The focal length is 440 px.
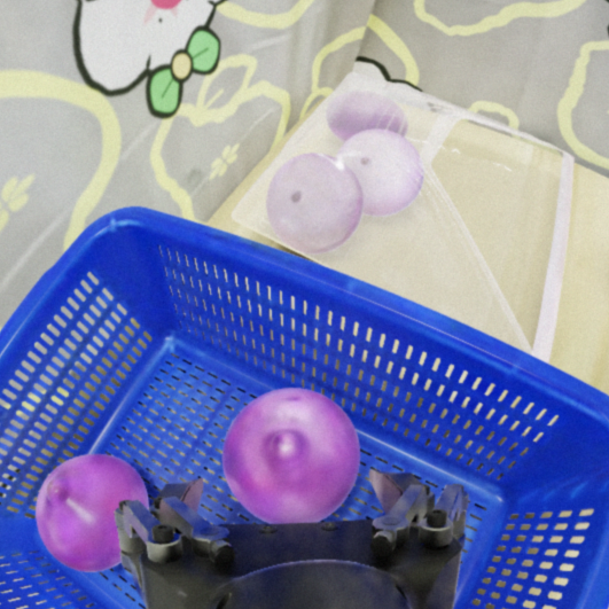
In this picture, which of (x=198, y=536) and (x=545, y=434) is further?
(x=545, y=434)

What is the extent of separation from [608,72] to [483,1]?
14.4 cm

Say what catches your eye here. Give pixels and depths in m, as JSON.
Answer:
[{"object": "onion", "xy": [291, 459], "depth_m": 0.207}, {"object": "blue plastic basket", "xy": [606, 475], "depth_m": 0.161}]

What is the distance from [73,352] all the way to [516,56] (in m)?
0.495

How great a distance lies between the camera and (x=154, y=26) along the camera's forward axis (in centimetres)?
27.0

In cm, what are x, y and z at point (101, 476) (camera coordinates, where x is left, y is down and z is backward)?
(11.8, 9.9, -22.1)

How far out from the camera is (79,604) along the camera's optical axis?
198 mm

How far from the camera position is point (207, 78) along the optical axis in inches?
13.50

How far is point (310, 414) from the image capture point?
0.746ft

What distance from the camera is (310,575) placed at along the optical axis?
0.074 metres

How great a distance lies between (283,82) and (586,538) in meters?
0.451

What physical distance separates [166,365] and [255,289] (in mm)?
115

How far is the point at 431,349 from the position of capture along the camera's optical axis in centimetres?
20.2

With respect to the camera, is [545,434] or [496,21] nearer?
[545,434]

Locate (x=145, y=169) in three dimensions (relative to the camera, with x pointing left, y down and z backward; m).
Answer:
(0.121, -0.107, -0.312)

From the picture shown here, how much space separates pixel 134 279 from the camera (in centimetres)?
28.6

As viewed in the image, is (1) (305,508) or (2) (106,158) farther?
(2) (106,158)

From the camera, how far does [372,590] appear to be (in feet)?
0.232
